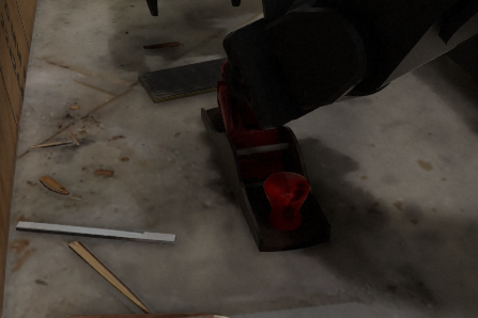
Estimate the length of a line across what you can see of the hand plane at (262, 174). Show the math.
Physical size ≈ 5.5 cm
Endpoints: (232, 188), (303, 158)
Apparent size = √((303 - 232)² + (188 - 158)²) = 77 px
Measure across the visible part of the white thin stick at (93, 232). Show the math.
Physical size ≈ 10.9 cm
Endpoints: (17, 226), (175, 239)
Apparent size = √((175 - 17)² + (239 - 226)²) = 159 px
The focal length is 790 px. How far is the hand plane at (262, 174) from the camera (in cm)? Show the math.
Depth = focal length · physical size / apparent size = 790 · 5.5 / 77 = 56.4 cm
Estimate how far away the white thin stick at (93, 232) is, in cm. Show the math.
Depth = focal length · physical size / apparent size = 790 · 10.9 / 159 = 54.2 cm
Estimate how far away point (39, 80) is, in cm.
71.9
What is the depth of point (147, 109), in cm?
66.9
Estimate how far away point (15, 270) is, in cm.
50.0
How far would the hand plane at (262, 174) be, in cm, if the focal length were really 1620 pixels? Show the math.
Depth = focal length · physical size / apparent size = 1620 · 5.5 / 77 = 115.7 cm
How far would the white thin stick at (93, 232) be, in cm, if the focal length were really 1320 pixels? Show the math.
Depth = focal length · physical size / apparent size = 1320 · 10.9 / 159 = 90.5 cm
